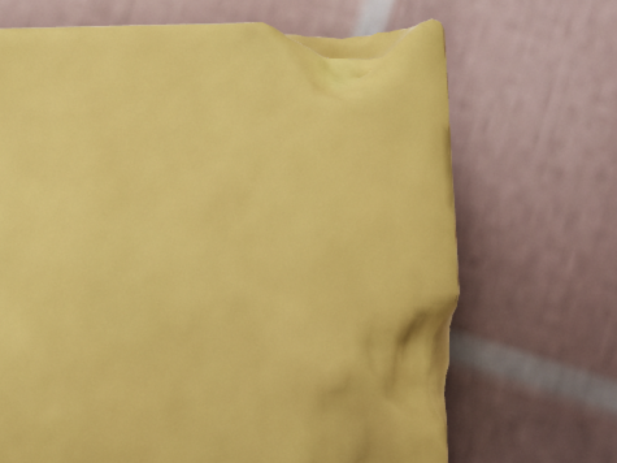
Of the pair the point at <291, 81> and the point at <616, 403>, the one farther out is the point at <616, 403>.
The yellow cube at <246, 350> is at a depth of 4.2 inches.
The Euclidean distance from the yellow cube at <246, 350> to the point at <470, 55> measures 2.0 inches.
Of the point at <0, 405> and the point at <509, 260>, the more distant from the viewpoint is the point at <509, 260>.
